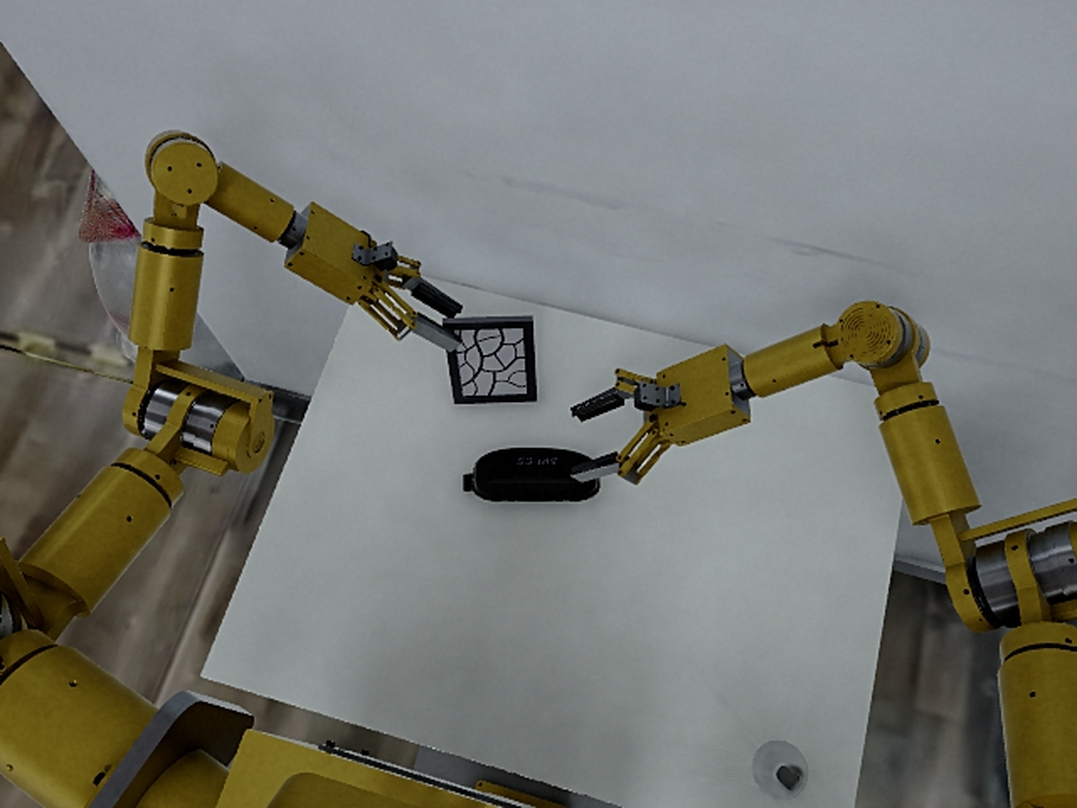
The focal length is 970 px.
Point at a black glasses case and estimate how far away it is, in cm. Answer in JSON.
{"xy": [497, 467], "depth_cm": 125.8}
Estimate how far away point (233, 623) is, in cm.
124.2
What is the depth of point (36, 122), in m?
2.489
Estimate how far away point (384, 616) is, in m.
1.241
